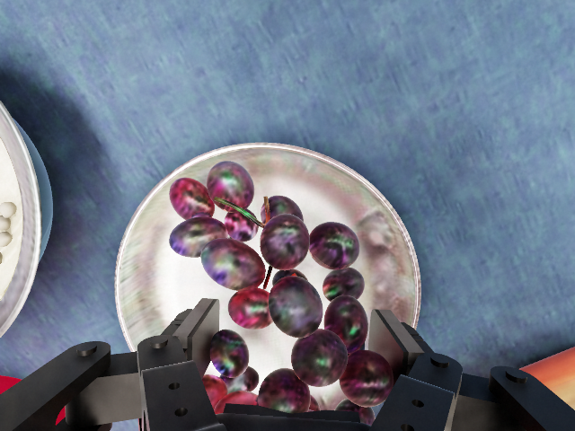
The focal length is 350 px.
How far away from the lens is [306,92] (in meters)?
0.161

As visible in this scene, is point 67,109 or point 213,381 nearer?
point 213,381

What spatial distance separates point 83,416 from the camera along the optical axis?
0.315 ft

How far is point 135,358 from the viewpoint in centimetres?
10.6

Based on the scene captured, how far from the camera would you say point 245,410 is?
81mm

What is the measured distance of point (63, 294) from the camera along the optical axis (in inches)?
7.02

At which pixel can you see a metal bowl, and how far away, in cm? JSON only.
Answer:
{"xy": [16, 145], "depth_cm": 12.6}

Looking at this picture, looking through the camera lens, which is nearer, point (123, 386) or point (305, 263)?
point (123, 386)

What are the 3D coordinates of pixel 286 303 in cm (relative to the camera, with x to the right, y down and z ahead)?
(0.0, 2.7, 10.6)

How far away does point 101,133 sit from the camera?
167 mm

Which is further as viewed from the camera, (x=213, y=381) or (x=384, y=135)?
(x=384, y=135)

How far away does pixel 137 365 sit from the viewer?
102 millimetres

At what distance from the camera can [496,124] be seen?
160 millimetres

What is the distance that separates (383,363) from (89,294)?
0.477ft

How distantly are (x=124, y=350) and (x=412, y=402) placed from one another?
15.5 centimetres

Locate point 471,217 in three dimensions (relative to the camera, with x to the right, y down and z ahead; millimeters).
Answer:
(86, 1, 166)

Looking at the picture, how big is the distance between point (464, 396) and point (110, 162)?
168mm
